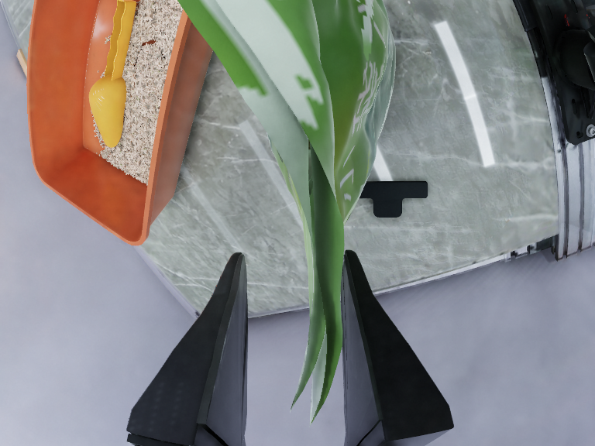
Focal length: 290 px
Is pixel (367, 283) farther from the camera than the yellow litter scoop at pixel (108, 90), or is it the other way around?
The yellow litter scoop at pixel (108, 90)

Assess if the black t-shaped slab at pixel (394, 193) is at a larger distance from the camera than pixel (190, 208). Reply YES or NO.
NO

From where this photo was taken, how far away is pixel (463, 289)? In centimeters, please.
42 cm

Figure out the depth difference between pixel (478, 232) and the closer pixel (194, 389)
In centimeters, please.
28 cm

Quick sanity check: pixel (261, 442) more than 15 cm out from the camera? Reply YES or NO.
YES

Depth reading at pixel (126, 128)? In centimeters, please.
38 cm

What's the straight distance from the black t-shaped slab at pixel (394, 193) over to the yellow litter scoop at pixel (108, 90)? In centimeters, please.
40 cm

